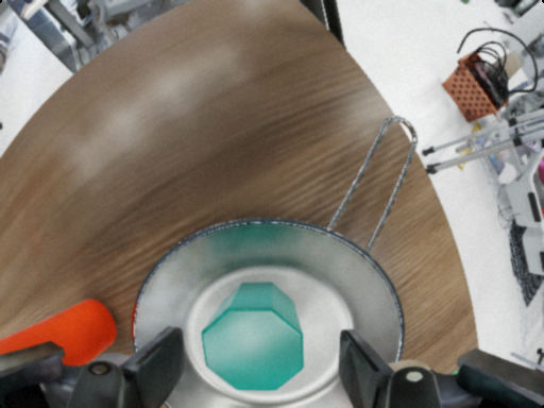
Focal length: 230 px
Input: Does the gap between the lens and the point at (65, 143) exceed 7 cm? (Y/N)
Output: Y.
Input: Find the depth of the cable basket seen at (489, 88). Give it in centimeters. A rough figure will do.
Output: 62 cm.
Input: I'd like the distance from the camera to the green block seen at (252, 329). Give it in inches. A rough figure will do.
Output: 3 in.
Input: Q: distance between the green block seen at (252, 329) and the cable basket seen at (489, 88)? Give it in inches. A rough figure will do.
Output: 49 in.
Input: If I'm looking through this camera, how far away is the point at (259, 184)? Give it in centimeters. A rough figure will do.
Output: 12 cm.
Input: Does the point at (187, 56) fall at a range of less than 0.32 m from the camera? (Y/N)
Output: Y.
